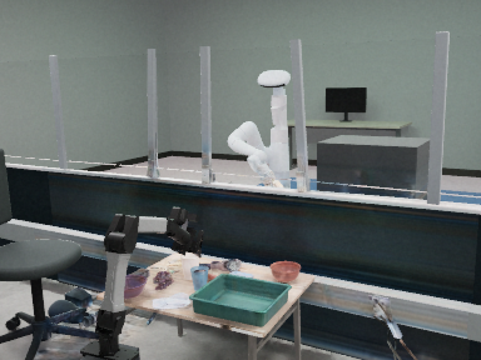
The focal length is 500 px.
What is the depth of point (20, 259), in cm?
238.1
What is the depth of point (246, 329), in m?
1.831
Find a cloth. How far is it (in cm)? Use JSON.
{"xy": [184, 299], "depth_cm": 208.4}
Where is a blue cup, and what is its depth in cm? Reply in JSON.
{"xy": [198, 284], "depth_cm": 214.6}
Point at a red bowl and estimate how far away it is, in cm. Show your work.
Position in the image: (284, 266)
Edges: (271, 271), (299, 271)
Apparent span = 299 - 271 = 28 px
Actual span ≈ 12.1 cm
Distance = focal length × actual span / apparent span = 500 × 12.1 / 28 = 216.1 cm
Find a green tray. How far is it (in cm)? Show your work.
Position in the image: (242, 300)
Edges: (195, 291), (282, 307)
Apparent span = √((282 - 195)² + (307 - 291)²) = 88 px
Actual span ≈ 35.2 cm
Distance = focal length × actual span / apparent span = 500 × 35.2 / 88 = 200.0 cm
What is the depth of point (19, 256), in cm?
241.6
